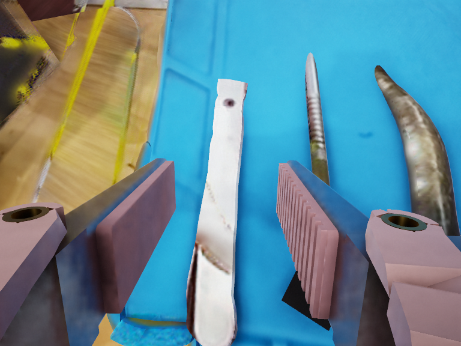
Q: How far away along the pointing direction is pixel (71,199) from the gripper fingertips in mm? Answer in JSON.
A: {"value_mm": 102}
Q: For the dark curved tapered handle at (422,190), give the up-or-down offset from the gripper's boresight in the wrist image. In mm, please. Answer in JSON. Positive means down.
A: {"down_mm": 5}
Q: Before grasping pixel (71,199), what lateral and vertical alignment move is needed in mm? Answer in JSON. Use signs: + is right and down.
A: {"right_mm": -122, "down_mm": 44}
